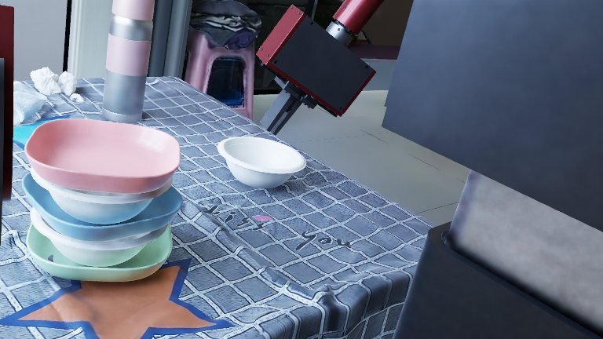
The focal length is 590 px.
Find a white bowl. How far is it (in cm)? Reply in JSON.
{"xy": [257, 162], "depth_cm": 95.5}
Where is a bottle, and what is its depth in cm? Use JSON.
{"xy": [118, 104], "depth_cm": 100.5}
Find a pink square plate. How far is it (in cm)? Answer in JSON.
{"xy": [69, 166], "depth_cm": 59.0}
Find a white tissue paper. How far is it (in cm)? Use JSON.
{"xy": [68, 86], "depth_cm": 107.4}
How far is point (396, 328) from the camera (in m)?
0.377
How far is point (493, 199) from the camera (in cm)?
32.2
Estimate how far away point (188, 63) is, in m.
2.457
